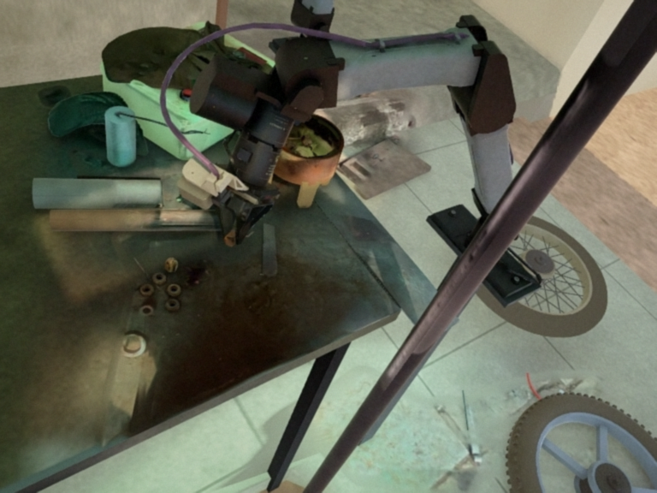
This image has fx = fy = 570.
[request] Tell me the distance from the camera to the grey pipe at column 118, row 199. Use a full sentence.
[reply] In this image, the depth of the grey pipe at column 118, row 199 is roughly 905 mm.
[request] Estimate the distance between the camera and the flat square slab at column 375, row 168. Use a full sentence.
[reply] Judging by eye, the flat square slab at column 375, row 168 is 2494 mm from the camera.
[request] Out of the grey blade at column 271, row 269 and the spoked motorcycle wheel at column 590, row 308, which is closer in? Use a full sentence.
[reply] Of the grey blade at column 271, row 269 and the spoked motorcycle wheel at column 590, row 308, the shallower in depth is the grey blade.
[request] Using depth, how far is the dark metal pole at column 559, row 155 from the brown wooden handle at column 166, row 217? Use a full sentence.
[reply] The straight-line distance between the dark metal pole at column 559, row 155 and the brown wooden handle at column 166, row 217 is 595 mm.
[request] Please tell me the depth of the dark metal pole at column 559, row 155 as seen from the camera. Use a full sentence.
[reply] The distance between the lens and the dark metal pole at column 559, row 155 is 573 mm.
